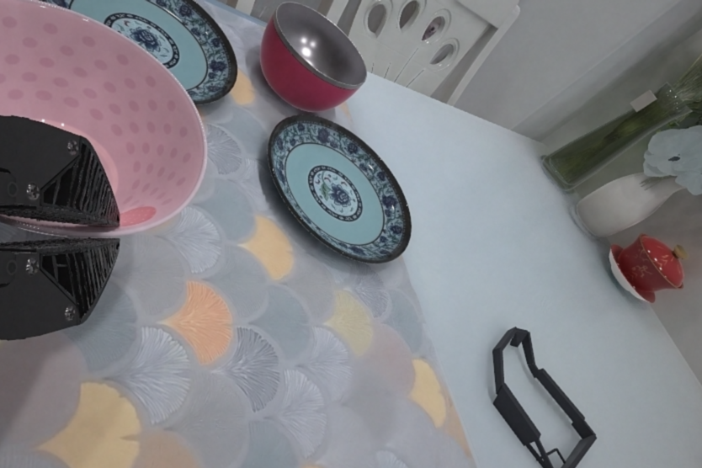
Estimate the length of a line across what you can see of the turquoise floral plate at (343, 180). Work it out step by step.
True size ≈ 17.9 cm
Edges: (276, 126), (403, 253)
Size in the image = √((403 - 276)² + (253 - 126)²) = 180 px
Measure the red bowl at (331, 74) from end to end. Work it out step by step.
True size ≈ 11.4 cm
Edges: (268, 21), (346, 99)
Size in the image = √((346 - 268)² + (99 - 21)²) = 110 px
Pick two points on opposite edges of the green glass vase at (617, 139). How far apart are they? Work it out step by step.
True size ≈ 6.3 cm
Edges: (606, 122), (625, 150)
Size in the image = √((625 - 606)² + (150 - 122)²) = 34 px
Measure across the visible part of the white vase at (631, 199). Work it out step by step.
True size ≈ 8.6 cm
Edges: (620, 177), (641, 220)
Size in the image = √((641 - 620)² + (220 - 177)²) = 48 px
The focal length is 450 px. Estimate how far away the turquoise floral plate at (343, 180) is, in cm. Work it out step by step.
Distance from the camera = focal length × true size / size in the image = 450 × 17.9 / 180 = 44.7 cm
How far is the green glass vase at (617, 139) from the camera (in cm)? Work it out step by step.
Distance from the camera = focal length × true size / size in the image = 450 × 6.3 / 34 = 83.4 cm
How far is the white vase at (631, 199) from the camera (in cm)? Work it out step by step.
Distance from the camera = focal length × true size / size in the image = 450 × 8.6 / 48 = 80.6 cm
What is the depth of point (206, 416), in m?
0.278
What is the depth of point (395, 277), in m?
0.455
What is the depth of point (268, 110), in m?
0.479
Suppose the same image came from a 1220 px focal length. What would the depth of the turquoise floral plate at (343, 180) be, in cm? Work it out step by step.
Distance from the camera = focal length × true size / size in the image = 1220 × 17.9 / 180 = 121.3 cm
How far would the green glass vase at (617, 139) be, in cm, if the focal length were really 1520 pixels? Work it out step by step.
Distance from the camera = focal length × true size / size in the image = 1520 × 6.3 / 34 = 281.6 cm
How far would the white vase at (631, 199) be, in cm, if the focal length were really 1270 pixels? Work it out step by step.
Distance from the camera = focal length × true size / size in the image = 1270 × 8.6 / 48 = 227.5 cm
